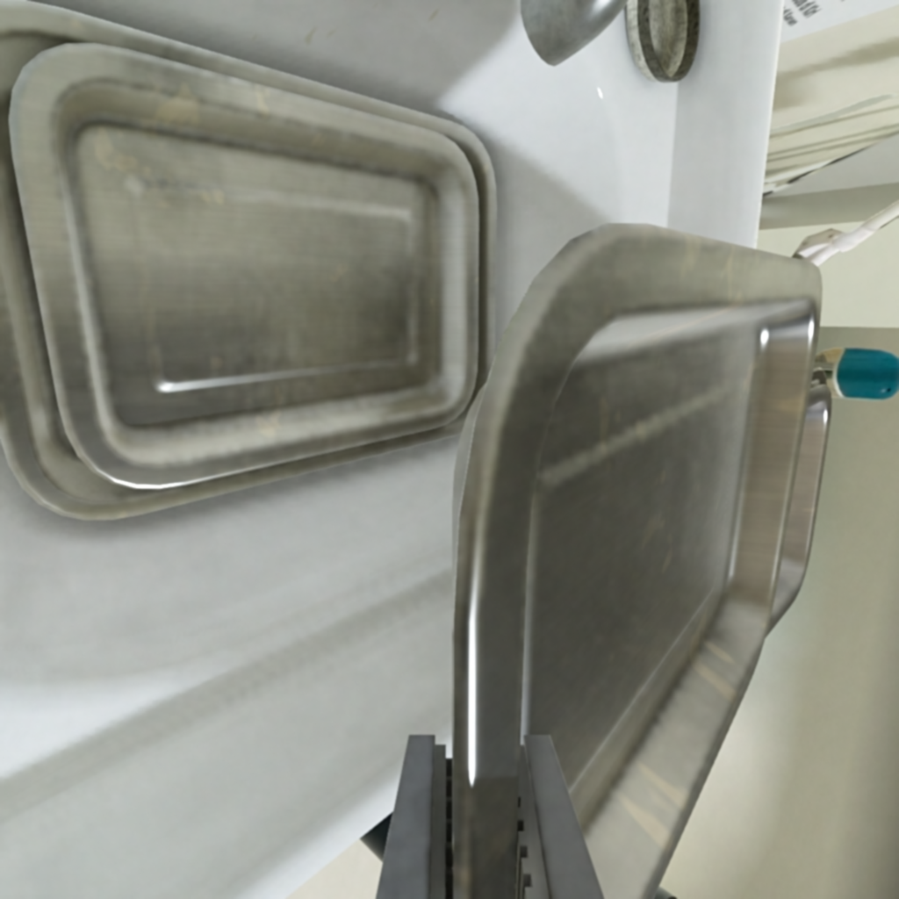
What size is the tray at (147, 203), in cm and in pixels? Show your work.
Real size ≈ 18.7 cm
Opposite edges: (226, 75), (297, 459)
Size in pixels = √((297 - 226)² + (459 - 75)²) = 391 px
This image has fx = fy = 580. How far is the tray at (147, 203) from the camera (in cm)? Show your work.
Depth = focal length · real size / size in pixels = 580 · 18.7 / 391 = 27.7 cm
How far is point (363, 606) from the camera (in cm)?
28.6
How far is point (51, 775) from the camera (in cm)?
19.6
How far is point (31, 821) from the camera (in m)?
0.189
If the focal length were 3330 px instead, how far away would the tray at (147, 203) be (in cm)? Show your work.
Depth = focal length · real size / size in pixels = 3330 · 18.7 / 391 = 159.3 cm
